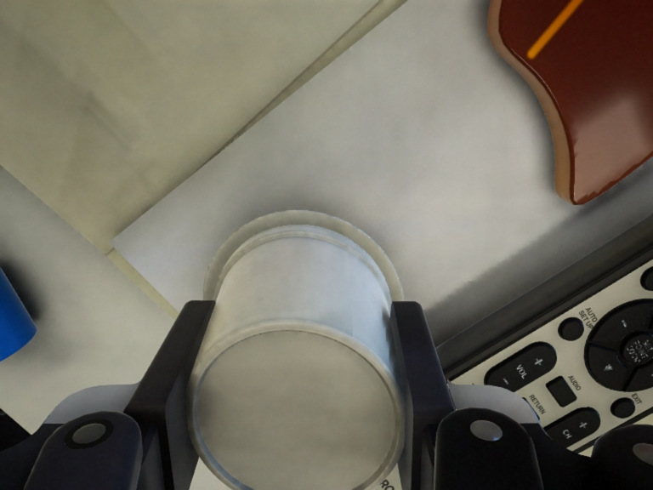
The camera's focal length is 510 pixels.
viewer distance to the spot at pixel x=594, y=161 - 13.5 centimeters.
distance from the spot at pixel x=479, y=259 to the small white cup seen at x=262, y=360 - 9.6 centimeters.
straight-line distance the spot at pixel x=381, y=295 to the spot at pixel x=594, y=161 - 7.2 centimeters.
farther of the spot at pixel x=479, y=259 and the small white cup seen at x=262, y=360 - The spot at pixel x=479, y=259.
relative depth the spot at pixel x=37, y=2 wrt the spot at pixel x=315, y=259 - 2.9 centimeters.
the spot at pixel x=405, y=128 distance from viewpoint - 14.3 centimeters.
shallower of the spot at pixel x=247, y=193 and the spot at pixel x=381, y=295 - The spot at pixel x=381, y=295.
